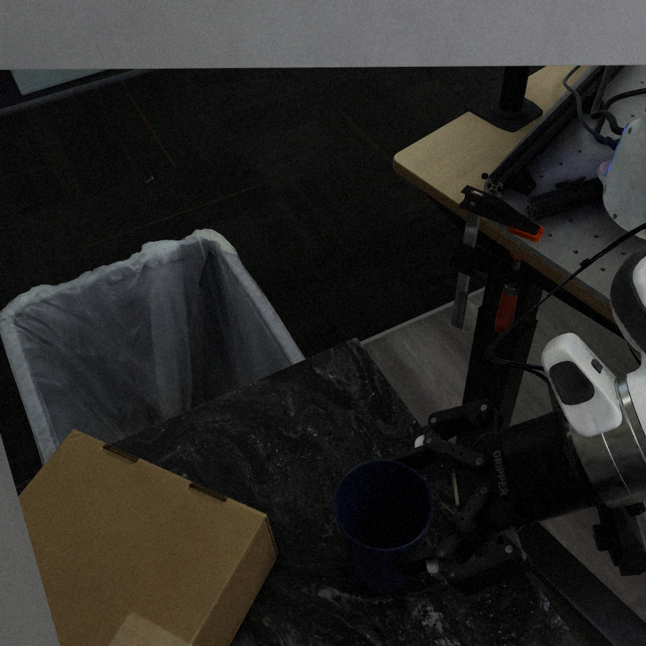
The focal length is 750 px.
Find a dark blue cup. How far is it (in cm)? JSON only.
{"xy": [383, 527], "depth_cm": 71.4}
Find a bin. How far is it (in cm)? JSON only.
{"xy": [38, 426], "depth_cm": 101.0}
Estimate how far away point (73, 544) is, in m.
0.643
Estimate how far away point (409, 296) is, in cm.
208.7
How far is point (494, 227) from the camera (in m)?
0.972
